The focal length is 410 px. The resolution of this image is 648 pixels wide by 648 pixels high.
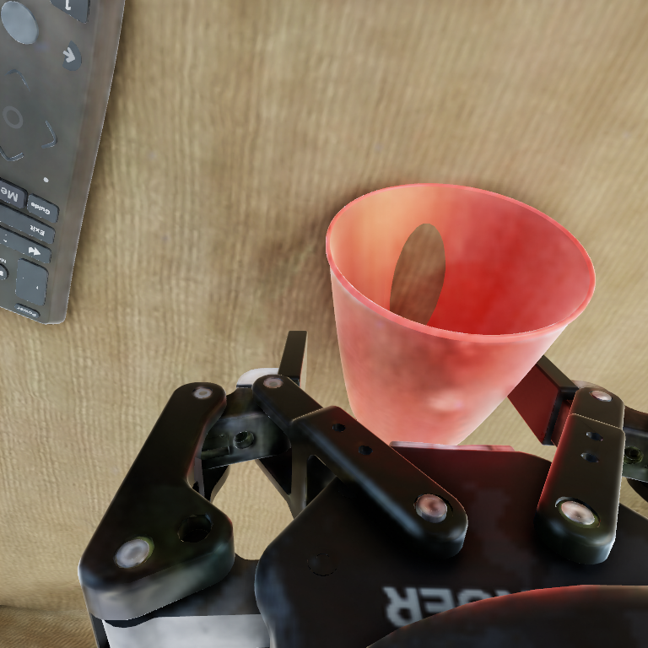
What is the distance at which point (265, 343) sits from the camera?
0.198m

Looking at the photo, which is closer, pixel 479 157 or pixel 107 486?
pixel 479 157

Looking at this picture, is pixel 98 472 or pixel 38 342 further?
pixel 98 472

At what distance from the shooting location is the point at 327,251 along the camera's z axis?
0.122 metres

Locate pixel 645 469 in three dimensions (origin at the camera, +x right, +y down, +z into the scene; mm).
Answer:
(88, 40, 114)

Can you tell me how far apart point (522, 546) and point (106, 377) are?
0.204 metres

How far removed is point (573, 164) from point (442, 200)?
4.8 cm

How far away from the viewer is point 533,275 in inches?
5.77

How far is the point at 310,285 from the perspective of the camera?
180 millimetres

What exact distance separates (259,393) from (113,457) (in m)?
0.184

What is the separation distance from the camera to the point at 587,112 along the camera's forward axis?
5.62 inches

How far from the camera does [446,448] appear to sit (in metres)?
0.098

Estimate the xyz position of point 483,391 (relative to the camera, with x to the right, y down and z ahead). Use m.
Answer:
(0.047, 0.020, 0.121)

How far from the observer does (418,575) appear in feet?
0.220

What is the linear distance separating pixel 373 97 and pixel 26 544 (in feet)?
1.189

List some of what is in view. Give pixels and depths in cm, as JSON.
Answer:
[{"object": "red cup", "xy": [499, 319], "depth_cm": 16.5}]

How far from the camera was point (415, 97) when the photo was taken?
0.139 m

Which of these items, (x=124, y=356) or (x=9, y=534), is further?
(x=9, y=534)
